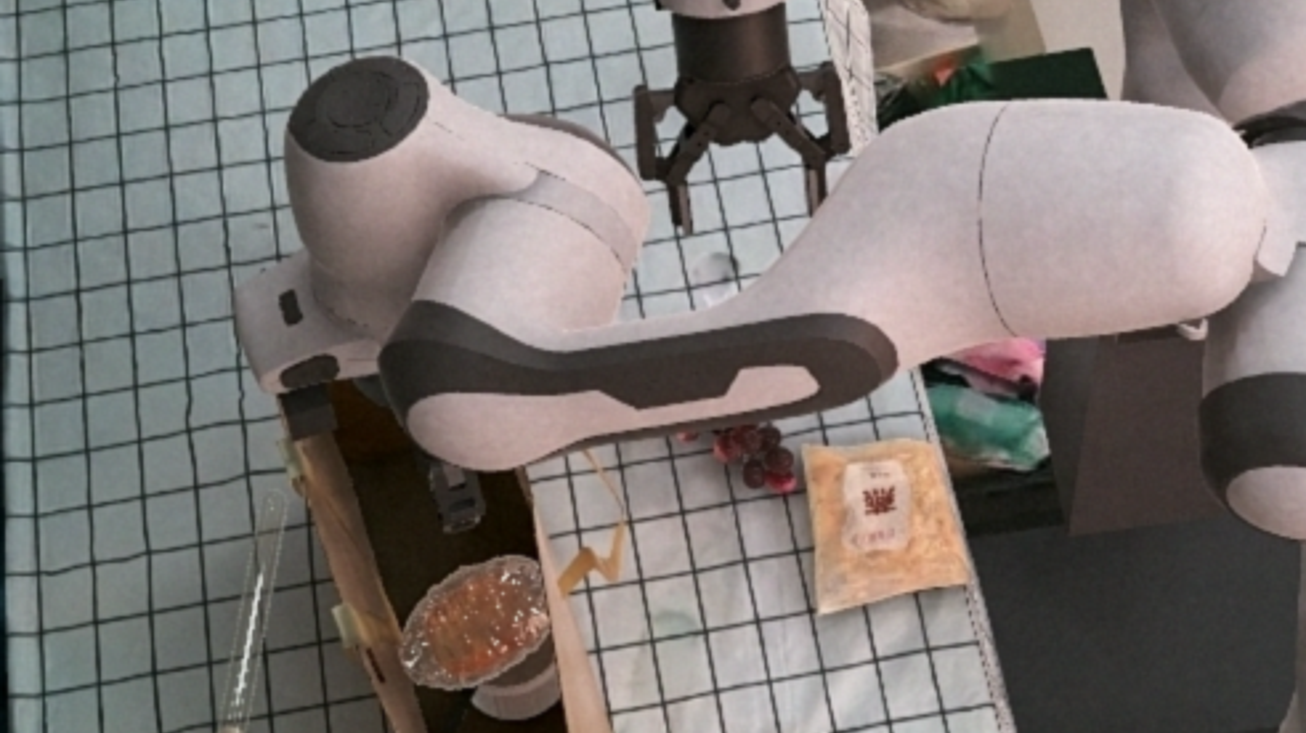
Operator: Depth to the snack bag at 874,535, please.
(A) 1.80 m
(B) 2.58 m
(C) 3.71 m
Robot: (A) 1.80 m
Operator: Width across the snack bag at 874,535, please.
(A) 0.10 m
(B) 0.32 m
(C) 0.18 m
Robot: (A) 0.10 m
